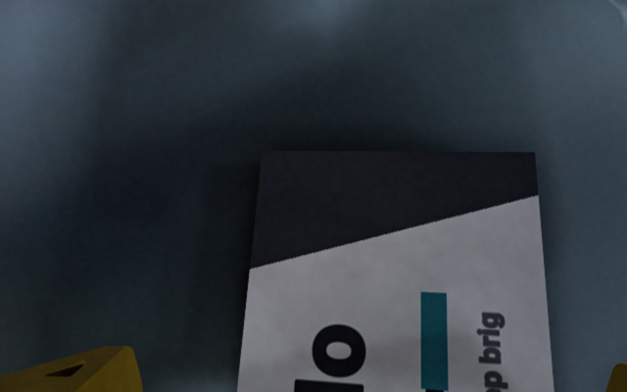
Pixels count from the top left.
**Depth of the spot at pixel (562, 13) from the viewer? I need it in centimetres. Return JSON.**
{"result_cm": 16.0}

**Horizontal and vertical move so the jaws point at the spot at pixel (366, 60)? I need it in centimetres. Return JSON. Positive means left and up.**
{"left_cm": -0.1, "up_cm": 3.7}

**Please estimate how far the spot at pixel (366, 60) lies ahead of the gripper tips along its pointing axis. I need it in centimetres. Return JSON.**
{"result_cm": 10.3}

**Is the tool tip left of the spot at pixel (562, 13)? Return JSON.**
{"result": true}

